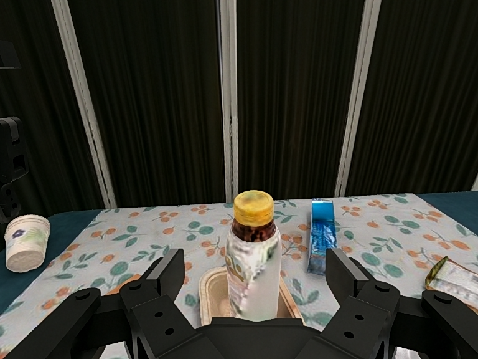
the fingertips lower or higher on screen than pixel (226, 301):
higher
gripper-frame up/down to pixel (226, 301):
down: 167 mm
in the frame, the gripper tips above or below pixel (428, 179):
below
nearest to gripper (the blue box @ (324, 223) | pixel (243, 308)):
pixel (243, 308)
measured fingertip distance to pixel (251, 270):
88 mm
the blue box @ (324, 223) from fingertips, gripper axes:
right: 150 mm; down: 80 mm; forward: 328 mm
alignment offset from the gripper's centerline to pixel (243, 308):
left: 10 mm; down: 106 mm
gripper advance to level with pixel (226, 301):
198 mm
